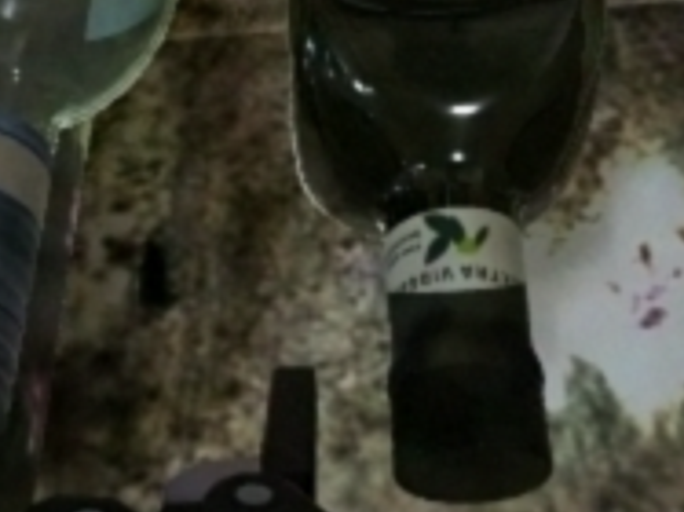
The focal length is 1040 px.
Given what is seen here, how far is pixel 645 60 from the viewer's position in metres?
0.491

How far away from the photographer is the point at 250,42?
518 mm

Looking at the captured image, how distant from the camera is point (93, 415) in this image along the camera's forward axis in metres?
0.408

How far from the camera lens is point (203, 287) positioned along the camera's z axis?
43.8 cm

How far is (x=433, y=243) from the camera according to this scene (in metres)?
0.218

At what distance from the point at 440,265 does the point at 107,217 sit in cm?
27.9

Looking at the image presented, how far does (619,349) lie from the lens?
0.409m

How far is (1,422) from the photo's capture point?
0.182 meters

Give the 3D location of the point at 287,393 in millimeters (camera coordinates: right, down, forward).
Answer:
(-8, 20, 149)

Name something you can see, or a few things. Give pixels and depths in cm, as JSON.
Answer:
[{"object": "dark glass bottle", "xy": [418, 42], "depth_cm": 22.3}]

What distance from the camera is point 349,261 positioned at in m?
0.440

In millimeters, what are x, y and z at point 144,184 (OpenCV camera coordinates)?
(-91, -33, 472)
